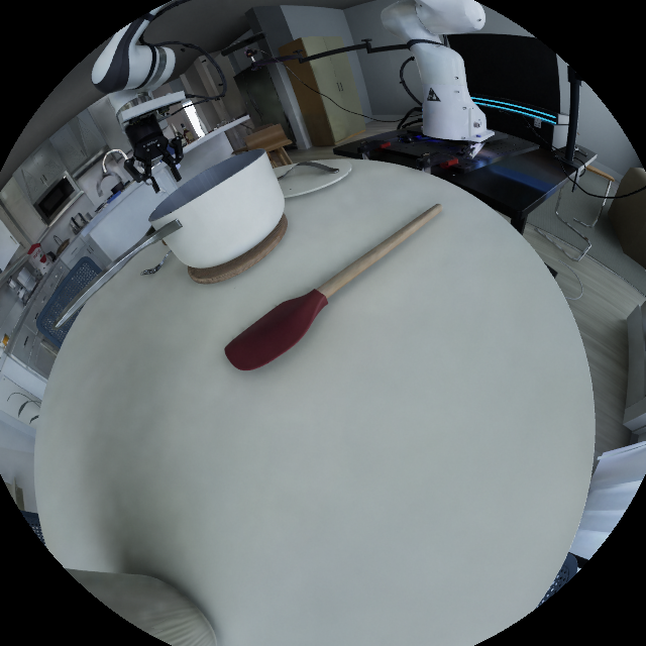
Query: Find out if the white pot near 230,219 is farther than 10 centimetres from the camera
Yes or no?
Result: yes
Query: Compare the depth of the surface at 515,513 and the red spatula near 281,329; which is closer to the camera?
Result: the surface at 515,513
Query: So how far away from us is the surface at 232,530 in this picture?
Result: 13.5 centimetres
